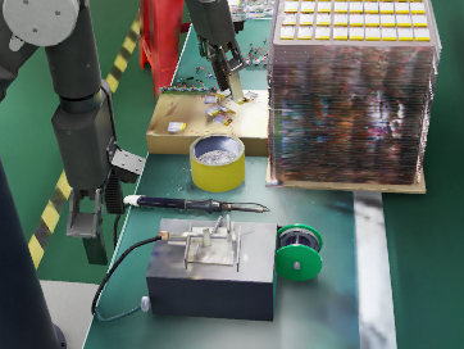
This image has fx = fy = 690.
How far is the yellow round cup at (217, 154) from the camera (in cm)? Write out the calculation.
True size ≈ 10.3 cm
Edges: (217, 132), (217, 192)
Apparent size = 192 − 132 = 60 px
Distance from the camera = focal length × true size / apparent size = 690 × 10.3 / 60 = 118.5 cm
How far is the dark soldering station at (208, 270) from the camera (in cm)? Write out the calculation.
True size ≈ 12.8 cm
Edges: (208, 220), (209, 318)
Apparent size = √((209 − 208)² + (318 − 220)²) = 98 px
Distance from the camera = focal length × true size / apparent size = 690 × 12.8 / 98 = 90.1 cm
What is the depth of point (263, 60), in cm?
141.6
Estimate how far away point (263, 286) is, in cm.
84.7
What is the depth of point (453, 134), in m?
1.201
